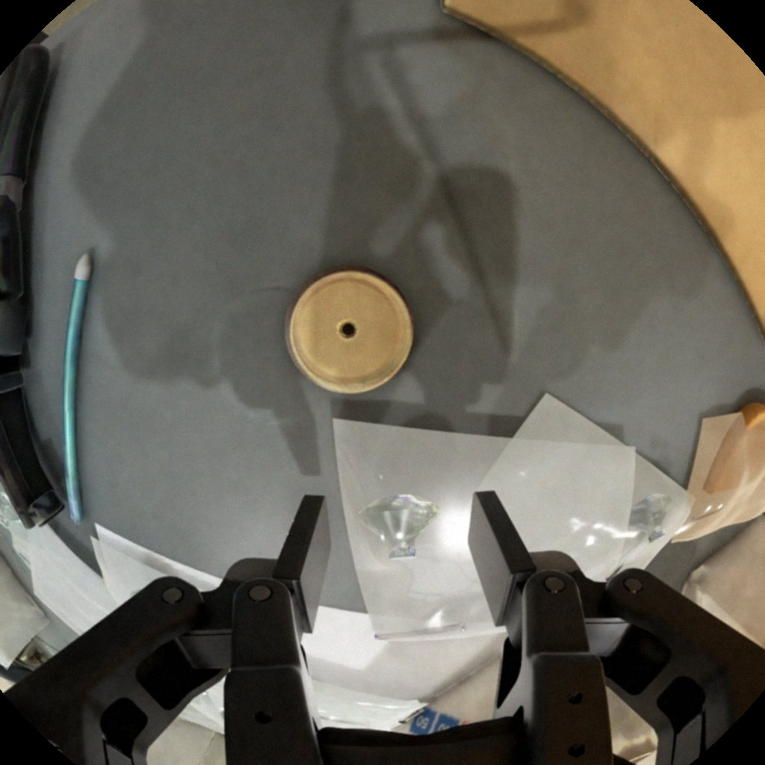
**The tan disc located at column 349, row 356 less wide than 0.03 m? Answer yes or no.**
no

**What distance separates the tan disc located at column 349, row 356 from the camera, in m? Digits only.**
0.106

